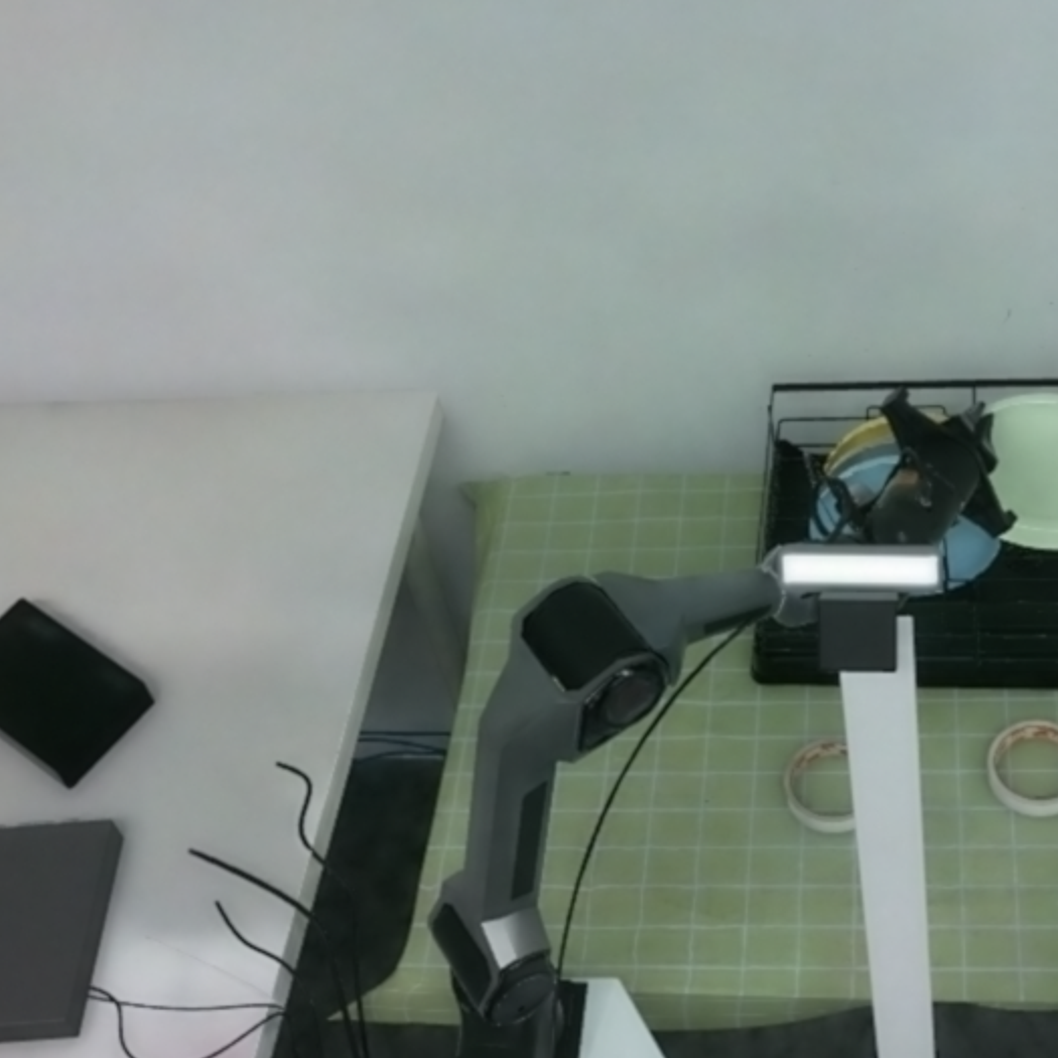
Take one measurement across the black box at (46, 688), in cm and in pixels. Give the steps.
Real size ≈ 12.0 cm
Edges: (6, 742), (84, 639)
Apparent size = √((84 − 6)² + (742 − 639)²) = 129 px
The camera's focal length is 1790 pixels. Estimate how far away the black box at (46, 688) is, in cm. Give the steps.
Depth = focal length × real size / apparent size = 1790 × 12.0 / 129 = 166.5 cm
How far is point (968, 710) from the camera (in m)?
1.71
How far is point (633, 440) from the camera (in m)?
1.99
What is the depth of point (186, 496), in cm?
189.1
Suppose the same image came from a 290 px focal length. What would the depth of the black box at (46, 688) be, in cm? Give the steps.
Depth = focal length × real size / apparent size = 290 × 12.0 / 129 = 27.0 cm
